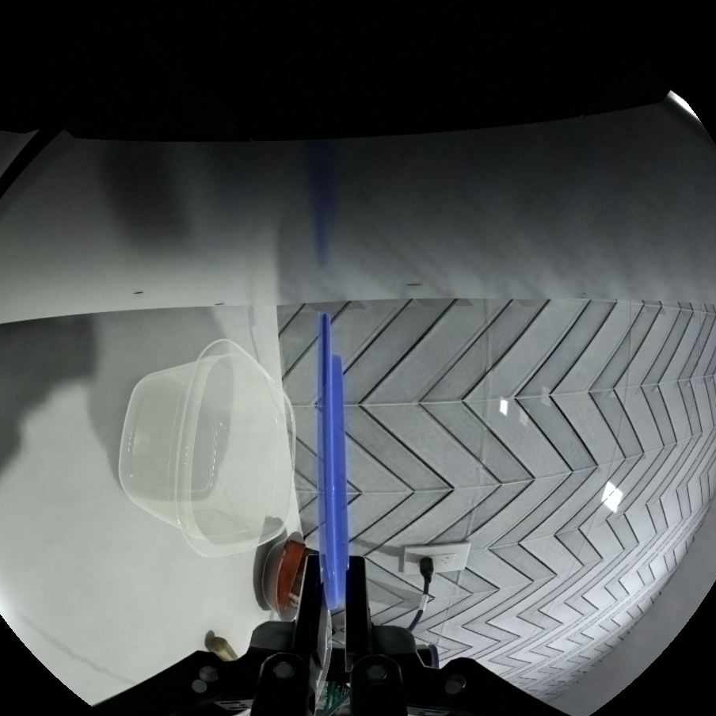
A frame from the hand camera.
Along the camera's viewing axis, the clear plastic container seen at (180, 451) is 9.9 centimetres out.
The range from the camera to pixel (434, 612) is 47.1 centimetres.
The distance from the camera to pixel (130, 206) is 1.6 centimetres.
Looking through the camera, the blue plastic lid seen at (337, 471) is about 8.6 centimetres away.
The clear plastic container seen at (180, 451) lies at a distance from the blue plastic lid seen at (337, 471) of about 6.5 centimetres.
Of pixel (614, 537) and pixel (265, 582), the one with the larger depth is pixel (614, 537).
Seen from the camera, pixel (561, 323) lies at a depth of 37.4 centimetres.
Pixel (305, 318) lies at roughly 40.4 centimetres from the camera.
